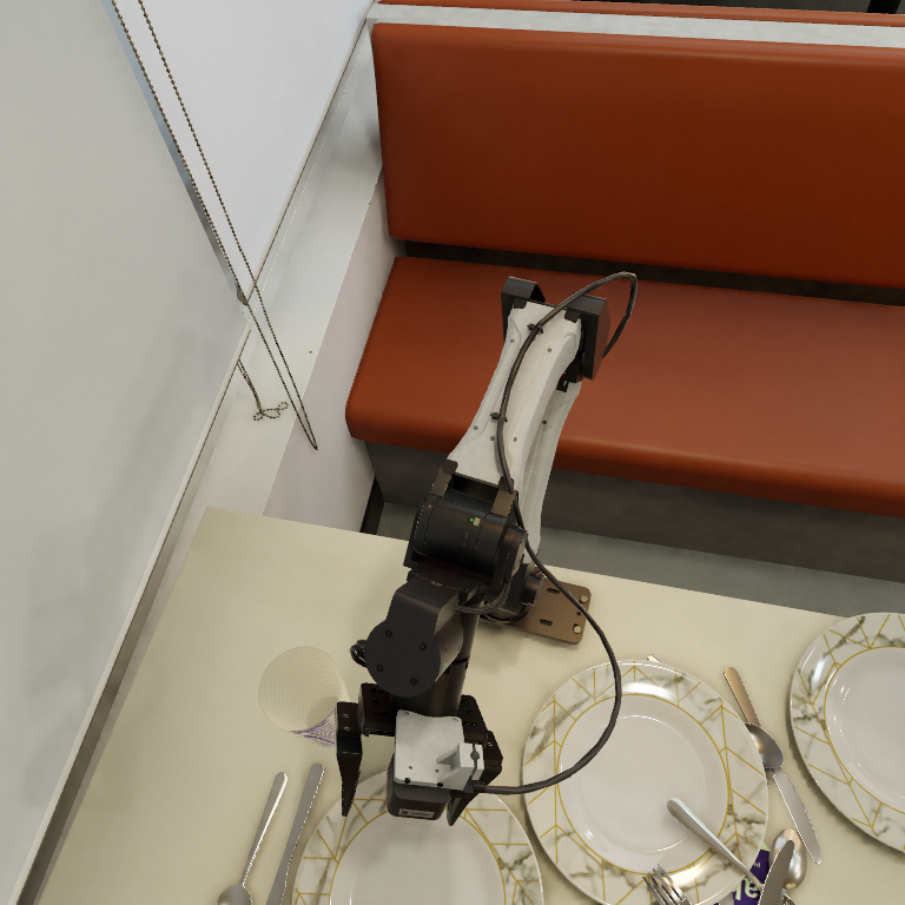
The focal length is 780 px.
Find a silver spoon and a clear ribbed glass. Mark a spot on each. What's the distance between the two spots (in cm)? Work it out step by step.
Silver spoon: pixel (279, 780), depth ≈ 86.5 cm
Clear ribbed glass: pixel (305, 692), depth ≈ 87.0 cm
Difference across the image ≈ 10.0 cm
Depth difference = 87.0 − 86.5 = 0.5 cm
Total distance = √(difference across the image² + depth difference²) = √(10.0² + 0.5²) = 10.0 cm
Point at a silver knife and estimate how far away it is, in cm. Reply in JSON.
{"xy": [778, 883], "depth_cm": 76.7}
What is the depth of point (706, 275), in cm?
163.7
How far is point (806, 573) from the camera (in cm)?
171.8
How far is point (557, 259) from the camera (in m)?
1.688
